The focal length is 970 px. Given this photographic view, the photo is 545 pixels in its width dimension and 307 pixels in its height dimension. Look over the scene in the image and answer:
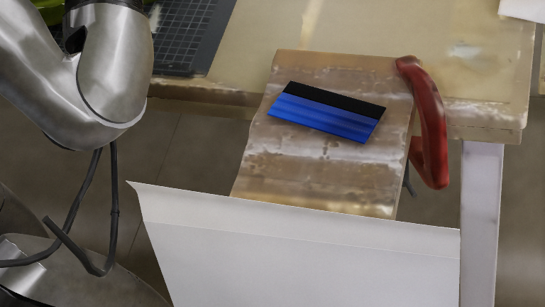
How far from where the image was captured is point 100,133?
0.712 meters

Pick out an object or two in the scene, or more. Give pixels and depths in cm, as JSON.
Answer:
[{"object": "red clamp", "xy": [426, 151], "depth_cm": 88.6}, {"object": "blue squeegee", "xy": [305, 98], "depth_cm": 86.8}]

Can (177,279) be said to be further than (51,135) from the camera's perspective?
Yes

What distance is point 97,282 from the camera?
3.211ft

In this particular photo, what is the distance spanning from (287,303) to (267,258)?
2.53 inches

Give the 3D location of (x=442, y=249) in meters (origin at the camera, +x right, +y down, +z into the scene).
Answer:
(0.128, 0.072, 0.730)

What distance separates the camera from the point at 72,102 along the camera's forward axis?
2.288 ft

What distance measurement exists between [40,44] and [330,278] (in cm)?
29.8

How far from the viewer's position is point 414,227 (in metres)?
0.707

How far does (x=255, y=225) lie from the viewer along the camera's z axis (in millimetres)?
767

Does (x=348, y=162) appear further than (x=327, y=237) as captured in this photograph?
Yes

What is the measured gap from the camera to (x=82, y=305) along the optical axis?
967 millimetres

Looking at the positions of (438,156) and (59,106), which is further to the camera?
(438,156)

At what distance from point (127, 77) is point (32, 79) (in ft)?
0.236

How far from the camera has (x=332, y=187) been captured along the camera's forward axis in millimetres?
801

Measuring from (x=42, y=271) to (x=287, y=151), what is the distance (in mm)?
273

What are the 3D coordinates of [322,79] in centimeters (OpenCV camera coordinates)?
(4.6, -6.8, 89.0)

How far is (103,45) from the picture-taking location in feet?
2.369
